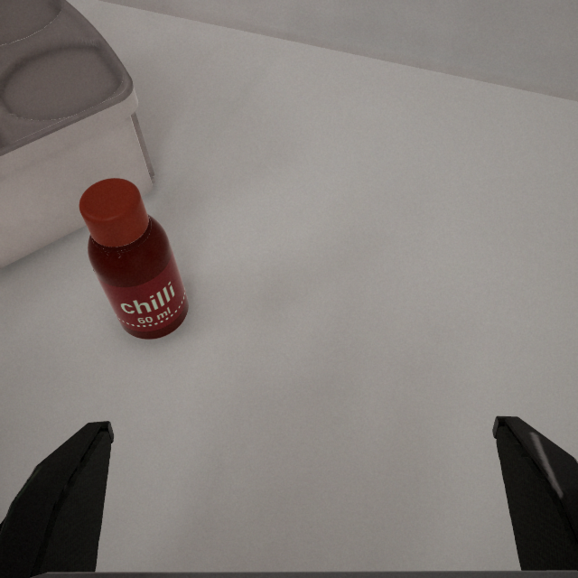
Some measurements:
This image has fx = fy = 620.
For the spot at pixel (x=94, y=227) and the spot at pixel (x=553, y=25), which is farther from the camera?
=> spot at pixel (x=553, y=25)
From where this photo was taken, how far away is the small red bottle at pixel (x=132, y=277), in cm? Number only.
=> 32.5
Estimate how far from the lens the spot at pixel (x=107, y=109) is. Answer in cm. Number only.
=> 38.0
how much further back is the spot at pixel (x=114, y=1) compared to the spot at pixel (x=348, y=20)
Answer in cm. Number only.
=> 9.1
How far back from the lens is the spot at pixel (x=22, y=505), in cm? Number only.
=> 10.5
